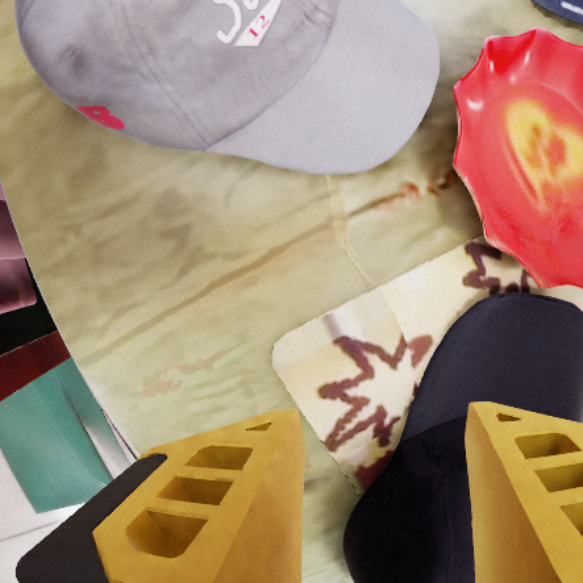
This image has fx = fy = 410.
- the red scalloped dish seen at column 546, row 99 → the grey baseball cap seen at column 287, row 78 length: 210 millimeters
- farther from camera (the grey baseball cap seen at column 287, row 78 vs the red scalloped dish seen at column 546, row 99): the red scalloped dish
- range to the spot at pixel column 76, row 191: 246 millimeters
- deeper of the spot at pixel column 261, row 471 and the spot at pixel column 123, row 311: the spot at pixel column 123, row 311
